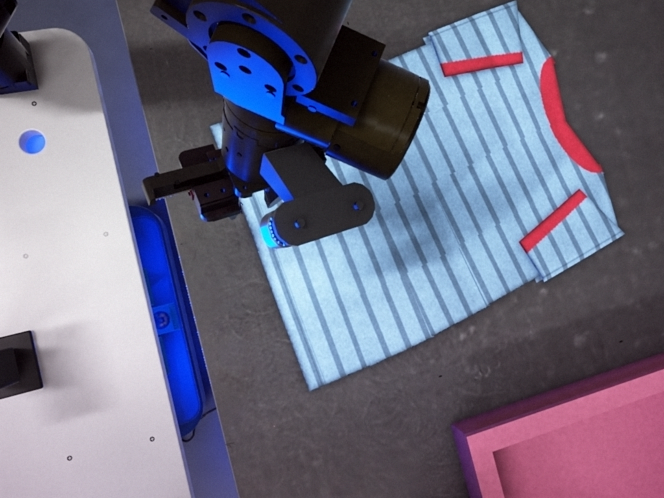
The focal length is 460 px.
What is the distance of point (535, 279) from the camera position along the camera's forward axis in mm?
563

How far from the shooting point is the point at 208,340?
19.55 inches

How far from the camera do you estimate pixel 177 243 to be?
0.500 meters

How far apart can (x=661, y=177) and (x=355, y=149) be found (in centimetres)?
54.9

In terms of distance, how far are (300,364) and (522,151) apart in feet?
1.228

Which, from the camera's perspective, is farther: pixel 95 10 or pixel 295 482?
pixel 95 10

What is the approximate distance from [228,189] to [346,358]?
0.851 feet

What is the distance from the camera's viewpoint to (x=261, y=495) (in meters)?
0.492

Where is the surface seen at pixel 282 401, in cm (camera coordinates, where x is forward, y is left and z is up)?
(50.4, 5.4, -16.7)

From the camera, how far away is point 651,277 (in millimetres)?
593

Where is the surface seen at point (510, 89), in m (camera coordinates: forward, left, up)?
(0.577, -0.224, 0.201)

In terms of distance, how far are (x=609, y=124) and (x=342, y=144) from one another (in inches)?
19.96

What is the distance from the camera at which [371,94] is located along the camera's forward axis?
243 mm

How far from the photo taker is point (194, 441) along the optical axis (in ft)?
3.884

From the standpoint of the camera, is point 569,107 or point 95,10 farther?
point 95,10

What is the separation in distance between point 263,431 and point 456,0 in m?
0.567

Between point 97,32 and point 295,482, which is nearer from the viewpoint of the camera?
point 295,482

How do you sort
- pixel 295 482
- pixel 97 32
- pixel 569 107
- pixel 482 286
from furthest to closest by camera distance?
pixel 97 32
pixel 569 107
pixel 482 286
pixel 295 482

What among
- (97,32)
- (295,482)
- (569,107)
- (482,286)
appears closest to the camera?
(295,482)

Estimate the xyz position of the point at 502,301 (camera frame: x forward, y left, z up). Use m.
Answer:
(0.556, -0.207, -0.063)

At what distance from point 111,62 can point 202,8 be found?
1.250 metres

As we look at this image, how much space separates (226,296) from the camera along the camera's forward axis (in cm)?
50.4

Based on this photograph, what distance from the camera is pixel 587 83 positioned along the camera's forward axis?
1.974ft
